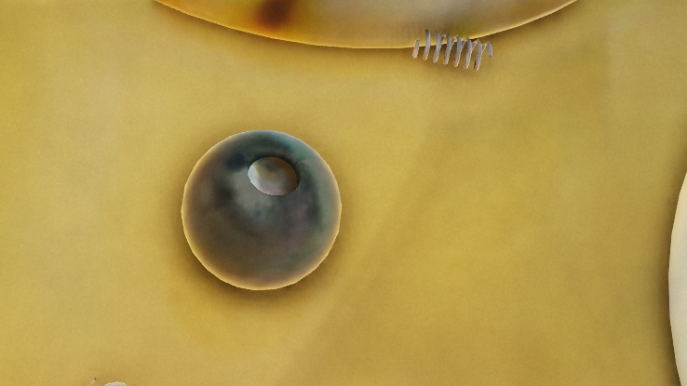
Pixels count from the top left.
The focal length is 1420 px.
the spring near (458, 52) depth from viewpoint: 7 inches.
